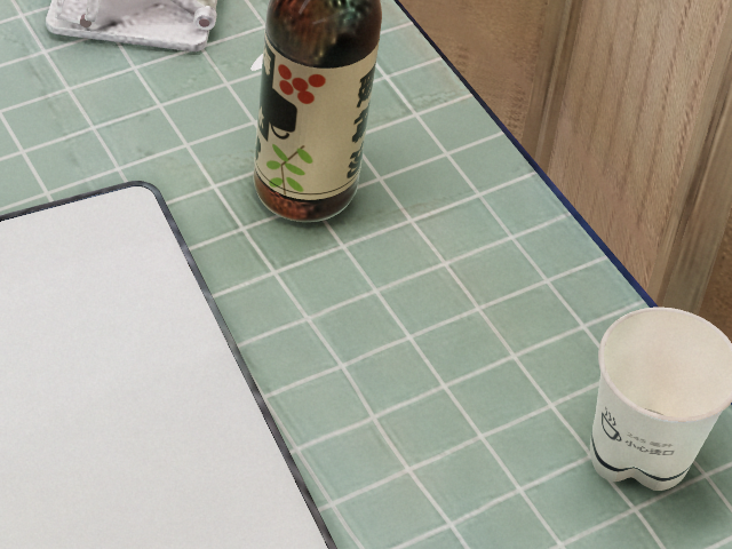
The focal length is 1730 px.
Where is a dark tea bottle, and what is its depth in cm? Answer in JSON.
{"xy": [310, 106], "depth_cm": 94.7}
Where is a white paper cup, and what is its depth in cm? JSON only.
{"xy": [652, 378], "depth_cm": 92.4}
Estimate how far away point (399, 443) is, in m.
0.923
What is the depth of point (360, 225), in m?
1.023
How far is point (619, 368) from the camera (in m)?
0.912
